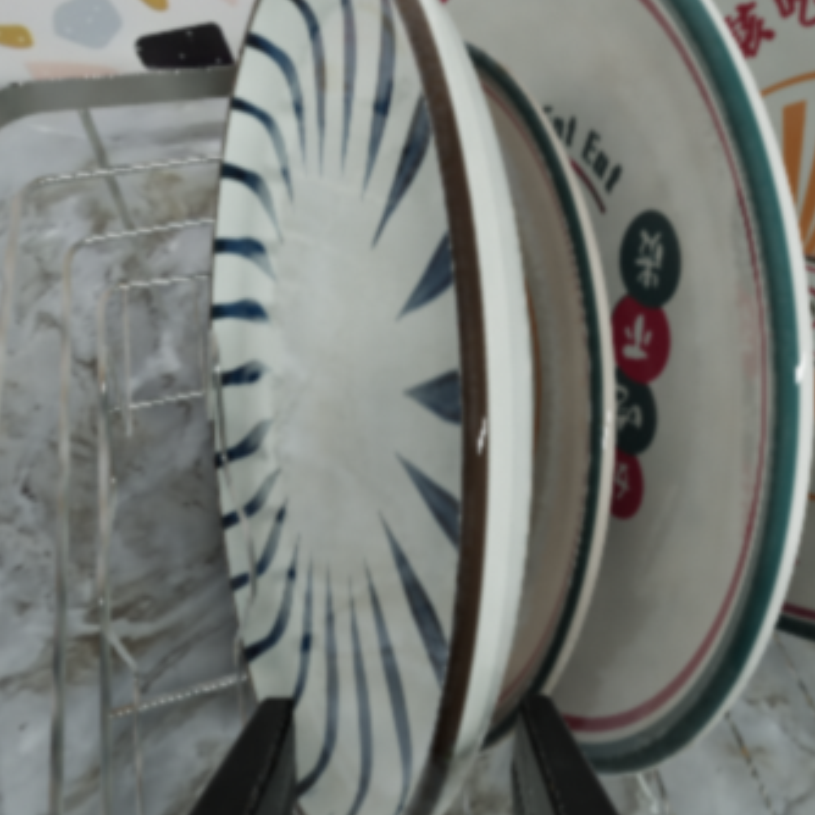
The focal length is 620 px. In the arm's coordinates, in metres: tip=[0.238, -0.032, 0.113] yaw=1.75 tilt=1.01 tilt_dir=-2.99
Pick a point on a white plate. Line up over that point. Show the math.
White plate: pixel (340, 486)
Spot straight below the gripper: (393, 736)
Gap right in the image ~ -0.015 m
Gap up in the image ~ 0.052 m
Image right, in the arm's axes = (cos(yaw), sin(yaw)) = (cos(1.75), sin(1.75)) = (-0.178, 0.984)
Image up, in the arm's axes = (-sin(yaw), cos(yaw)) = (-0.984, -0.178)
Move = gap right * image right + gap up * image up = -0.015 * (-0.178, 0.984) + 0.052 * (-0.984, -0.178) = (-0.048, -0.024) m
Target = tip + move = (0.238, -0.032) + (-0.048, -0.024) = (0.190, -0.056) m
Length of the move = sqrt((-0.048)**2 + (-0.024)**2) = 0.054 m
Lined up to begin with (within 0.02 m)? 0.054 >= 0.02, so no
